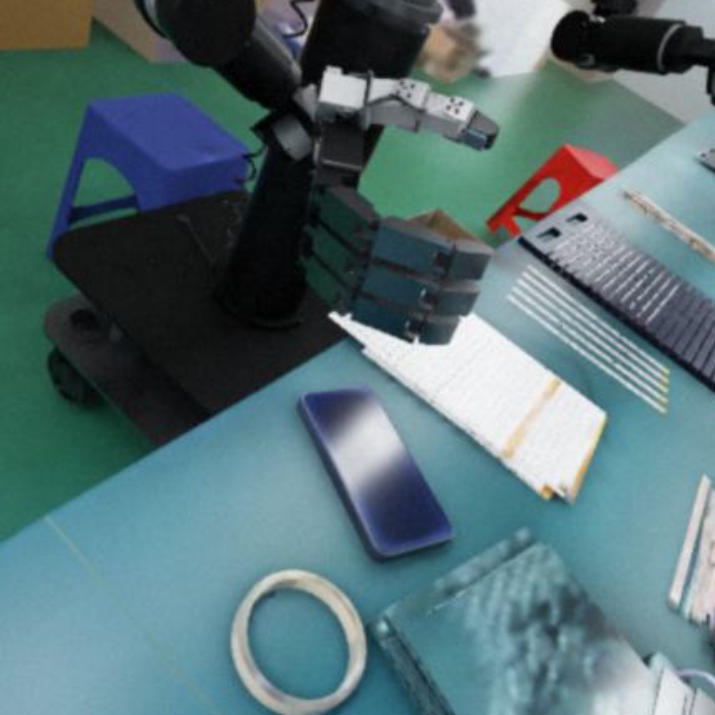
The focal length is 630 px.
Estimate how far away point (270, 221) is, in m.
1.01
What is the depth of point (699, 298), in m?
1.06
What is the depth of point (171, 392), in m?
1.19
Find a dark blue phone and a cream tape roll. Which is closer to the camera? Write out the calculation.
Dark blue phone: pixel (347, 417), depth ~ 54.9 cm
Cream tape roll: pixel (285, 580), depth ~ 42.4 cm
Compare the depths: 42.4 < 54.9
Closer: cream tape roll
